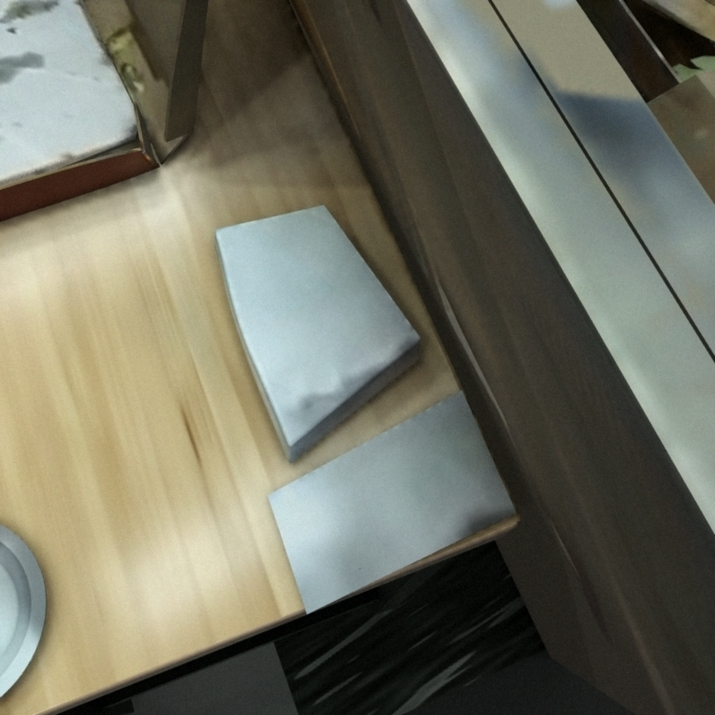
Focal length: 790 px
### I need the width of the flat grey rectangle. Use cm. Leave out the unit.
10.6

### Longest visible extent of the flat grey rectangle? Use cm. Leave out the unit.
19.1

### i need the depth for the flat grey rectangle
Use cm. Leave out the unit.
65.0

